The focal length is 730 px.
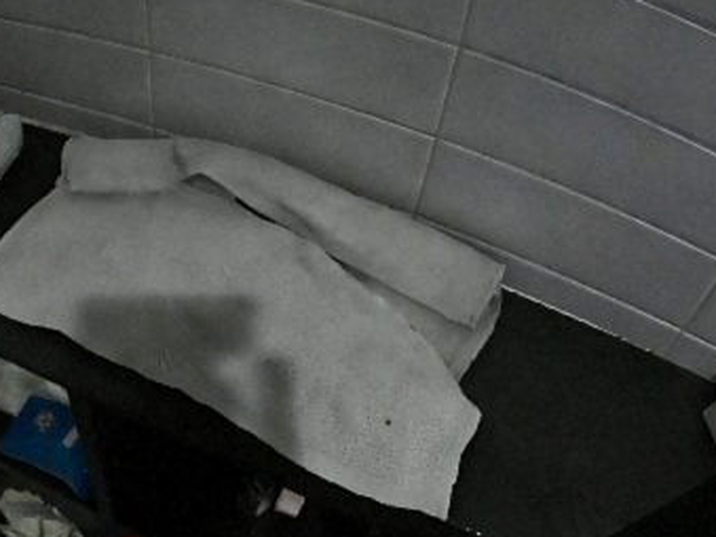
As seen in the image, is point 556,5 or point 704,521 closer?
point 704,521

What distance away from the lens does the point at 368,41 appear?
47.4 cm

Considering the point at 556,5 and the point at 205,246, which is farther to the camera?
the point at 205,246

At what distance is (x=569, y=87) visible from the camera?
0.447 m

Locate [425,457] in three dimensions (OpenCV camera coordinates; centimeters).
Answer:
(4.4, 11.5, 43.9)

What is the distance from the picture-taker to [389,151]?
52.8 cm

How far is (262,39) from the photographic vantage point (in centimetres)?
49.8

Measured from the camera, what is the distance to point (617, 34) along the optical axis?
0.411m

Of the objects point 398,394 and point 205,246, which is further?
point 205,246

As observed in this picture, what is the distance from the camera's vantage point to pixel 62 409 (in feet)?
2.283

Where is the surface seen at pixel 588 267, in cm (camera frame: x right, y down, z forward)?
(17.4, -0.4, 53.1)

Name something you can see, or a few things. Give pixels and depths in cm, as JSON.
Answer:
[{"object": "white towel", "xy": [229, 269], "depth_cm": 50.6}]

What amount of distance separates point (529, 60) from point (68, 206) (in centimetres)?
35.6

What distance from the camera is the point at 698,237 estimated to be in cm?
47.8

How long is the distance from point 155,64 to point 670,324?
0.446 m

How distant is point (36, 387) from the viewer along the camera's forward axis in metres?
0.715

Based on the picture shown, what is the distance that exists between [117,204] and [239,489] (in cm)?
32.9

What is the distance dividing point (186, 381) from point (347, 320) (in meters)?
0.114
